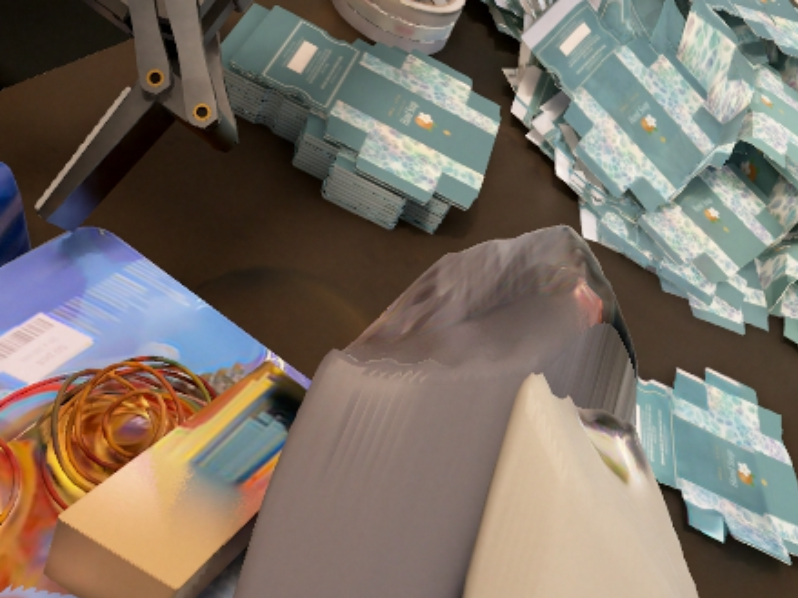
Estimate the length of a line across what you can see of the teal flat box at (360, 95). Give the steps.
Physical size ≈ 16.1 cm
Opposite edges: (247, 39), (488, 159)
Size in pixels = √((488 - 247)² + (159 - 39)²) = 269 px
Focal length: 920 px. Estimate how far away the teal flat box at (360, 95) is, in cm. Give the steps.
Distance = focal length · physical size / size in pixels = 920 · 16.1 / 269 = 55.1 cm
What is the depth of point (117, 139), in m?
0.320
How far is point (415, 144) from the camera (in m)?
0.550
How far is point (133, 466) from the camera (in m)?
0.265
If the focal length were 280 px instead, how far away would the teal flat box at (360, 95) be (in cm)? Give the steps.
Distance = focal length · physical size / size in pixels = 280 · 16.1 / 269 = 16.8 cm
